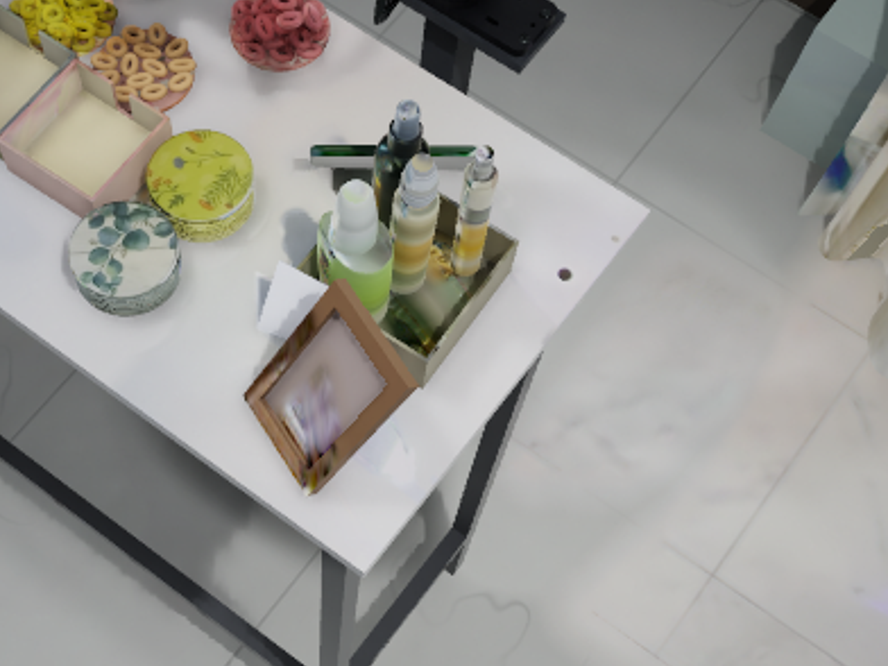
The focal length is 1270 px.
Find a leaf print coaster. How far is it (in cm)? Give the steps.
Pixel: (137, 241)
Edge pixels: (67, 250), (178, 250)
Size in the image = 178 - 67 = 111 px
True size: about 10.2 cm
Distance = focal length * true size / size in the image = 1270 * 10.2 / 111 = 116.7 cm
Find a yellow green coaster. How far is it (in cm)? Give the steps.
Pixel: (177, 186)
Edge pixels: (144, 176), (253, 176)
Size in the image = 253 - 144 = 109 px
True size: about 10.1 cm
Distance = focal length * true size / size in the image = 1270 * 10.1 / 109 = 117.7 cm
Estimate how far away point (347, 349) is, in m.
1.051
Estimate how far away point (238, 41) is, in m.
1.267
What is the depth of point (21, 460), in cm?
212.5
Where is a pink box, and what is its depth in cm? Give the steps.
Pixel: (62, 159)
Edge pixels: (47, 197), (115, 93)
Size in the image = sqrt((115 - 47)^2 + (197 - 93)^2) = 124 px
True size: about 12.1 cm
Distance = focal length * true size / size in the image = 1270 * 12.1 / 124 = 123.9 cm
